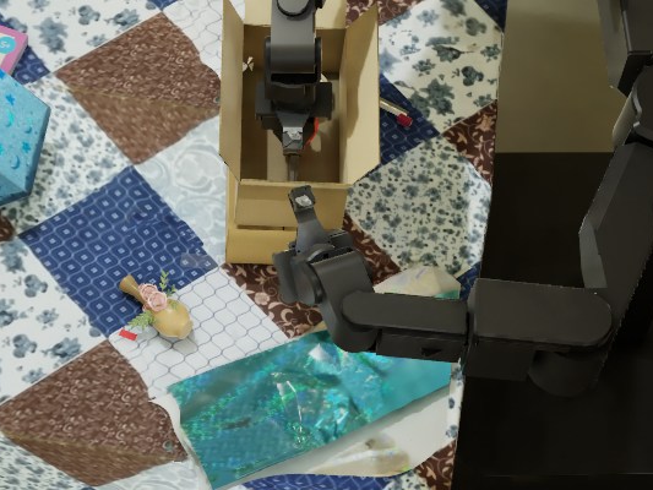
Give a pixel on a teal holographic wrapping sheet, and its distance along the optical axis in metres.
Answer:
[241, 415], 3.056 metres

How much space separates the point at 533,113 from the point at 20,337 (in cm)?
143.8

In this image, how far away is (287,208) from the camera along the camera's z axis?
3086 millimetres

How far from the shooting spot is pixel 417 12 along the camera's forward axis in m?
3.451

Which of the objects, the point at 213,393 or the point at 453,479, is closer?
the point at 213,393

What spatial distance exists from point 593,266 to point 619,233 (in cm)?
5.1

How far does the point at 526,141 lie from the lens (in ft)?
13.824

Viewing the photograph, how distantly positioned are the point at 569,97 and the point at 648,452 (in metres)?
0.882

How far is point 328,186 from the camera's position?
3.013m

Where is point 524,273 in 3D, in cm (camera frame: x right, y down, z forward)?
(32.5, 4.7, 378.3)

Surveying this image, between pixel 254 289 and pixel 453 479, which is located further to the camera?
pixel 453 479

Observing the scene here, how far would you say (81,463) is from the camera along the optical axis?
3062mm

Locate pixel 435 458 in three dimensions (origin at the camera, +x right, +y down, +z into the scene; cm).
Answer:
(14.5, 28.4, 306.4)

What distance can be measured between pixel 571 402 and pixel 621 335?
0.459 feet

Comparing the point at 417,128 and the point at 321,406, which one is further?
the point at 417,128

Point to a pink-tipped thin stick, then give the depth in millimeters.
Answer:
(388,107), 3340 millimeters

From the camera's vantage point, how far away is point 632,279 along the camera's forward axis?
2772 millimetres

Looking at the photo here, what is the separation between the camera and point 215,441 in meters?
3.030

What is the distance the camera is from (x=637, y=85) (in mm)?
2912
